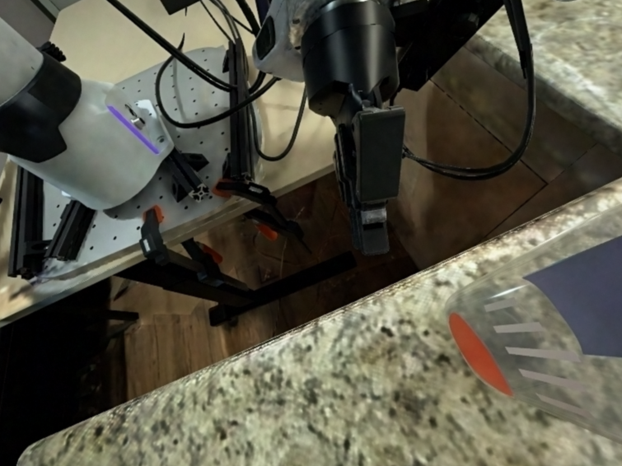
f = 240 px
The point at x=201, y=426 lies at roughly 6.7 inches from the camera.
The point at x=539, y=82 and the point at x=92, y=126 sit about 19.1 inches from each other.
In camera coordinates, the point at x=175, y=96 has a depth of 18.7 inches.
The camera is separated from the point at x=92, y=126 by 11.1 inches.
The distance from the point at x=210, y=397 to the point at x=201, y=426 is 0.7 inches.
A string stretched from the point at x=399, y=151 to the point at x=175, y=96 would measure 20.2 inches.
